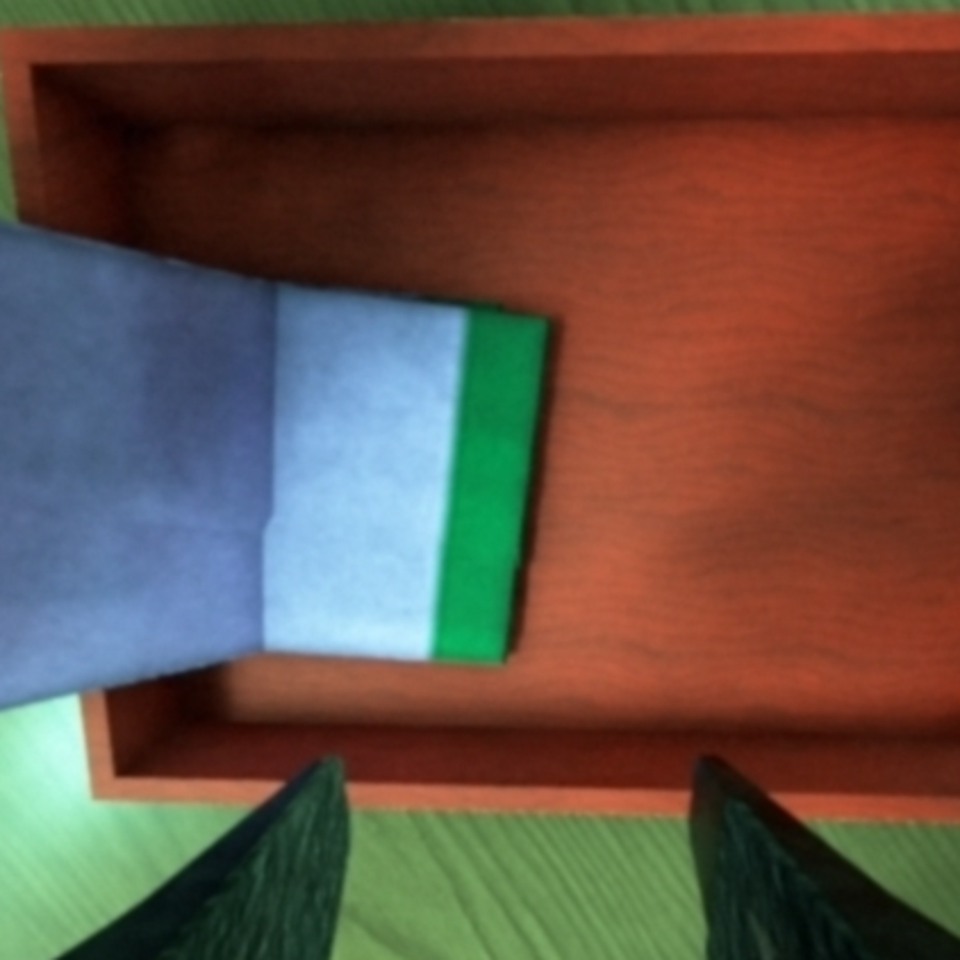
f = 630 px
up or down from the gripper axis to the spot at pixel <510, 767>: down
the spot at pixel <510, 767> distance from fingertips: 11 cm
